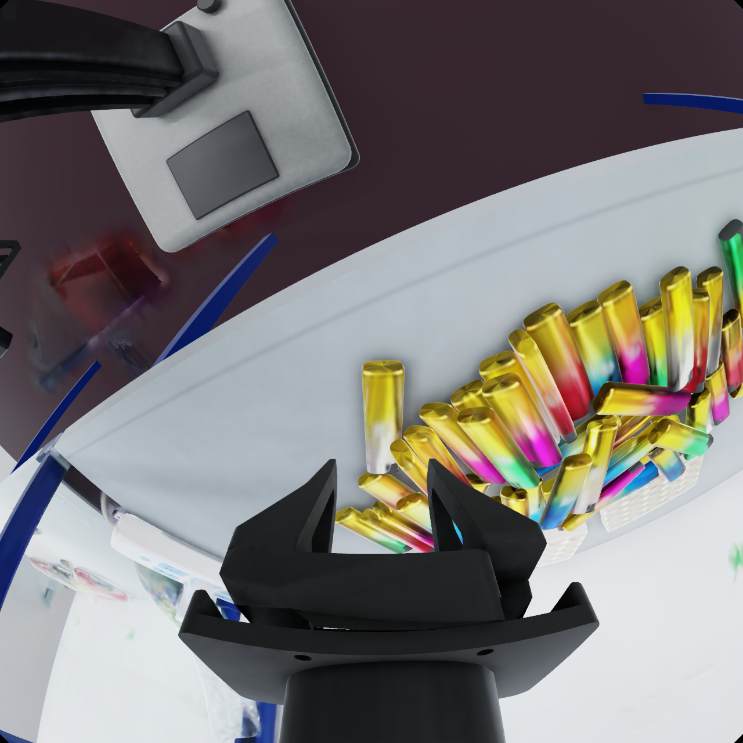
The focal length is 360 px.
how far left right up down to get on the gold-silver lighter located at (377, 427)
left: 2 mm, up: 3 mm

My camera shows the white power strip located at (162, 554); should I move up or down in this frame to point straight at it?
down

Along the approach axis only, how far from the fingertips to the gold-pink lighter located at (623, 332)?
17 mm

What's the end-effector-frame vertical offset between the gripper's line and the green-gold lighter located at (502, 442)?
up: 3 mm

what correction lines the end effector up with the gold-red lighter located at (558, 412)? horizontal and vertical
right: 94 mm, up: 19 mm

How far must the arm move sideways so the gripper is aligned with the gold-pink lighter located at (623, 332)?
right: 125 mm

